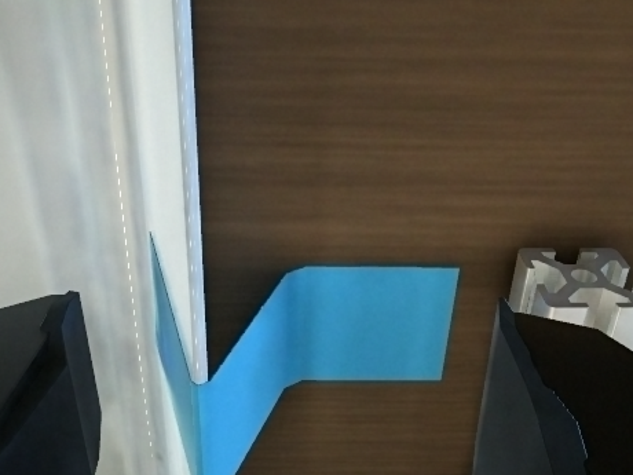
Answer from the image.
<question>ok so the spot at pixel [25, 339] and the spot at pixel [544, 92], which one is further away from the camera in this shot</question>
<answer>The spot at pixel [544, 92].</answer>
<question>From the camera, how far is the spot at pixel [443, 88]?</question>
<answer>Approx. 12.9 cm.</answer>
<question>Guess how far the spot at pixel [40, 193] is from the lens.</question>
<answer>Approx. 13.3 cm.</answer>
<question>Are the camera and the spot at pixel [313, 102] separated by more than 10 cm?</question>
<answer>Yes.</answer>
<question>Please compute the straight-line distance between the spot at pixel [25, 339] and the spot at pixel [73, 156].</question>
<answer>Approx. 6.5 cm.</answer>
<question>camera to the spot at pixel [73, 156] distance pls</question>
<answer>Approx. 12.9 cm.</answer>
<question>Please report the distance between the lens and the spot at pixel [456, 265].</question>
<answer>Approx. 14.8 cm.</answer>
